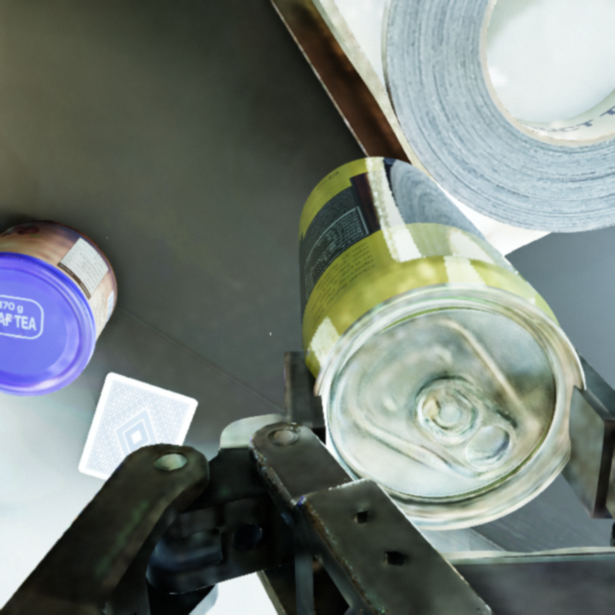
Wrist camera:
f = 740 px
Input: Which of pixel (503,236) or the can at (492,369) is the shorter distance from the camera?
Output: can at (492,369)
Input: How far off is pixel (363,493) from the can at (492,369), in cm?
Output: 5.5
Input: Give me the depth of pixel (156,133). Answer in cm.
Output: 42.5
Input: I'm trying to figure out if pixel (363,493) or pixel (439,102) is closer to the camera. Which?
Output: pixel (363,493)
